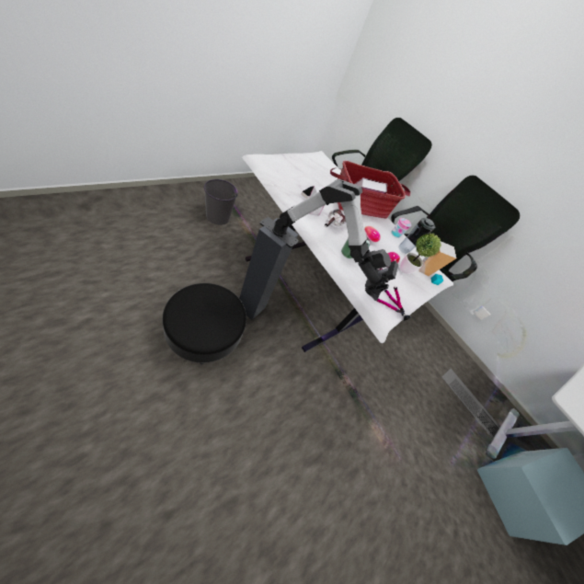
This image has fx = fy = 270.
(1) what depth is the green potted plant located at x=412, y=263 at
(in feet) Number only.
Solution: 4.5
(2) Say which is nearer to the lens: the spot at x=399, y=89 or the spot at x=269, y=188.
Solution: spot at x=269, y=188
(3) Depth to the spot at x=550, y=283, please. (in feet) Number only.
Solution: 5.6
(4) Is it the spot at x=159, y=439 or the spot at x=169, y=212 that's farther from the camera?
Solution: spot at x=169, y=212
(5) Quick one: the spot at x=578, y=71 nearer the lens than the spot at x=246, y=136?
Solution: yes
